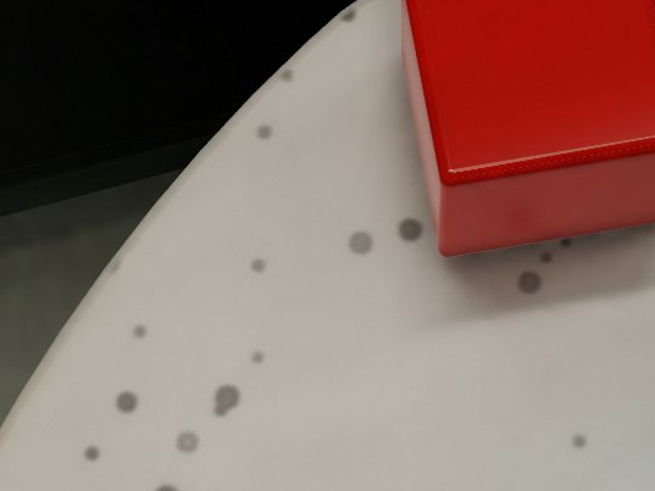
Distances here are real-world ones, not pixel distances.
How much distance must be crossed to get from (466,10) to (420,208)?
33mm

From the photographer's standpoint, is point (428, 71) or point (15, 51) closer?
point (428, 71)

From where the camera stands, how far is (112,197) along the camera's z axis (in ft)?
3.497

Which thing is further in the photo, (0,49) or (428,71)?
(0,49)

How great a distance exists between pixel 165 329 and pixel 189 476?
0.020 metres

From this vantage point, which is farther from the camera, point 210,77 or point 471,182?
point 210,77

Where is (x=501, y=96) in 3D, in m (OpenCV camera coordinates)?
(0.021, -0.018, 0.436)

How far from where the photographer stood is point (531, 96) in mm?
436

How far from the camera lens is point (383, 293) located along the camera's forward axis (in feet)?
1.507

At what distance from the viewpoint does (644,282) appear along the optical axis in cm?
45.9

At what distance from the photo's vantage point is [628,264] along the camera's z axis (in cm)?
46.0

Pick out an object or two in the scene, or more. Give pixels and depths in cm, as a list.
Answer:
- red toy (538,35): 43.9 cm

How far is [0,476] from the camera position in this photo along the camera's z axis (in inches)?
17.82

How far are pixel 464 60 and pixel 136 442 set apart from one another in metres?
0.064

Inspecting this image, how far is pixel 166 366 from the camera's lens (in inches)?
17.99

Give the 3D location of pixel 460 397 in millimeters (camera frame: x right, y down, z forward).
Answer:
(17, 19, 455)

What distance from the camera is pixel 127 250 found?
462mm
